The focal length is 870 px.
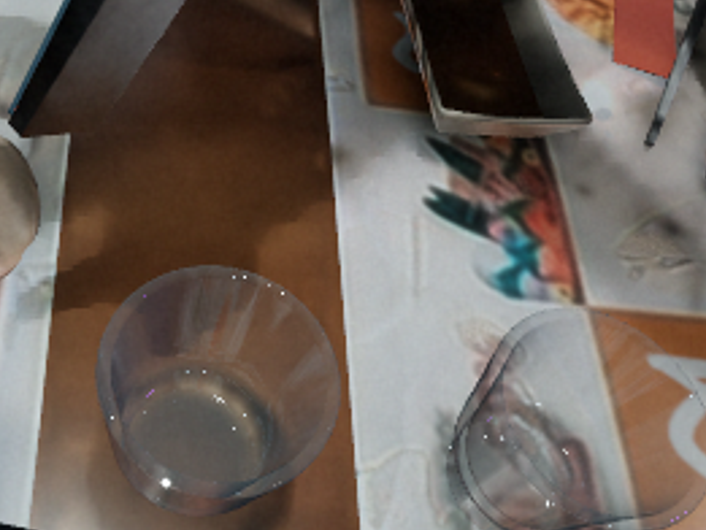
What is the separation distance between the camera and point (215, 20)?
317 millimetres

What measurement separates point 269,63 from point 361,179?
5.9 centimetres

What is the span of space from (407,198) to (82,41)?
153 mm

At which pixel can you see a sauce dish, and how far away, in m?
[507, 28], 0.340 m

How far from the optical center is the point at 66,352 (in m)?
0.233

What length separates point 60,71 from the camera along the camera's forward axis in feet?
0.536

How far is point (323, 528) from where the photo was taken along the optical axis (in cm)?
23.1

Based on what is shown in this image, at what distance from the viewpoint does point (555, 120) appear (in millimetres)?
301

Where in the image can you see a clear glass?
(558, 390)

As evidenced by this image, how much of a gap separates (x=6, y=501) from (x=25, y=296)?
0.187 feet

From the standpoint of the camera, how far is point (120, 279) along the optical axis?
0.249 metres

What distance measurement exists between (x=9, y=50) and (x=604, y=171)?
0.711 feet

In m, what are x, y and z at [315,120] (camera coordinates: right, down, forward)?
(-0.014, -0.051, 0.305)

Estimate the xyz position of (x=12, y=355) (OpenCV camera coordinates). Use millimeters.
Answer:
(-92, 25, 226)

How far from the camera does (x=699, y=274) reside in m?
0.317

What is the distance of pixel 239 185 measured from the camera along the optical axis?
28.0 centimetres

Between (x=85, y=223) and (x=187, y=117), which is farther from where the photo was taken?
(x=187, y=117)
